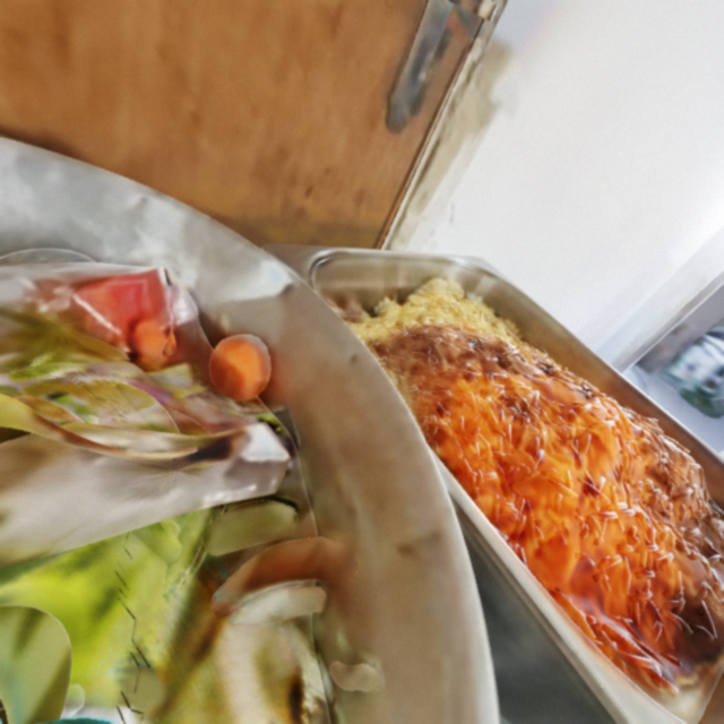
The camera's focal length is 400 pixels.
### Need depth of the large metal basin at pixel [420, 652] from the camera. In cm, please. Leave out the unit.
13.2

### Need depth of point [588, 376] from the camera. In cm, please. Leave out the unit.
37.2

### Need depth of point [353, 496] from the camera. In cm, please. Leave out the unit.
18.3

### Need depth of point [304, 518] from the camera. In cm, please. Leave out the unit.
18.6

